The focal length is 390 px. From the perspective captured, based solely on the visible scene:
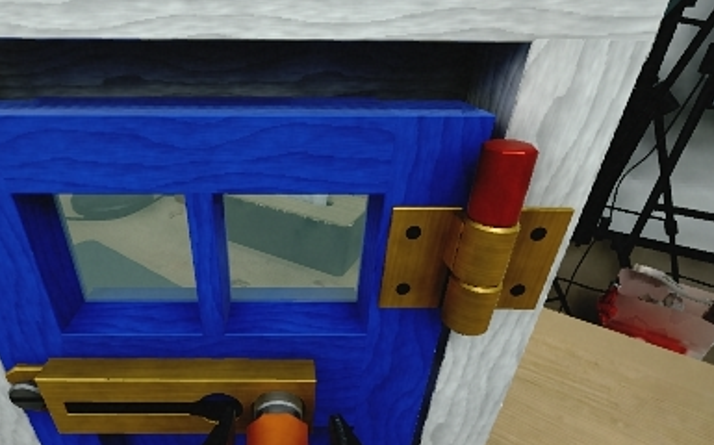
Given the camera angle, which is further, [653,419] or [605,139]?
[653,419]

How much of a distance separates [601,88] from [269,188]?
0.087 meters

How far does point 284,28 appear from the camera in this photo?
0.091 meters

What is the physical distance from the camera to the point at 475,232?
0.111 m

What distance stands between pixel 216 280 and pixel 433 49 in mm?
99

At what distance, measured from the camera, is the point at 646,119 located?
1.083 m

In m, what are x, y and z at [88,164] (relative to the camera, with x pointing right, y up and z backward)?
(-0.074, 0.016, -0.093)

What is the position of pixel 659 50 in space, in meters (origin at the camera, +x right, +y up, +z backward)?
(0.957, 0.563, -1.540)

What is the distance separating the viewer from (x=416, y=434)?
0.175 m

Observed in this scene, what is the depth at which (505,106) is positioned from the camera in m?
0.114

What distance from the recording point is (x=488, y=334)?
0.146 m

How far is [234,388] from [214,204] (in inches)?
2.56

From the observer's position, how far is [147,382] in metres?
0.118

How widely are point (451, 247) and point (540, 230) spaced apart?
0.089ft

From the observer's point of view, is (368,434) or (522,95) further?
(368,434)

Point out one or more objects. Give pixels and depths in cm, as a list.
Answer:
- pin (509, 188): 10.4 cm
- track (121, 395): 11.9 cm

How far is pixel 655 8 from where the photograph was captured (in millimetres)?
105

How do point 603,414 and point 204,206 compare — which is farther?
point 603,414
